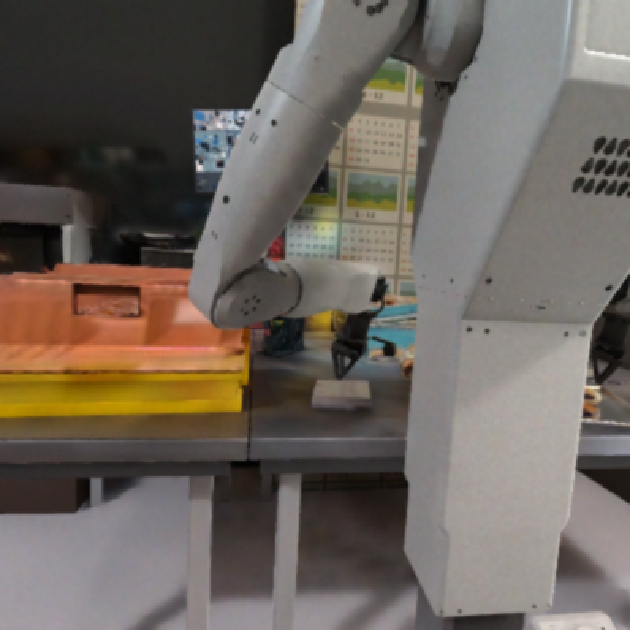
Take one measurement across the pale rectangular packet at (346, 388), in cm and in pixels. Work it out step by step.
True size: about 12.3 cm
Edges: (315, 387), (368, 390)
Size in pixels = sqrt((368 - 315)^2 + (390 - 387)^2) = 53 px
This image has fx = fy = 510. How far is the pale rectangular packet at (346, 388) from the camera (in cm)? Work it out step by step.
Depth = focal length * true size / size in pixels = 510 * 12.3 / 53 = 118.4 cm
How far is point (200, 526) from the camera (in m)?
0.936
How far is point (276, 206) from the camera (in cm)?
65.0
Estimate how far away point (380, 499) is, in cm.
214.7
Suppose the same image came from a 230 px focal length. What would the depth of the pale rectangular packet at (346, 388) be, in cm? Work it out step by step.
Depth = focal length * true size / size in pixels = 230 * 12.3 / 53 = 53.4 cm
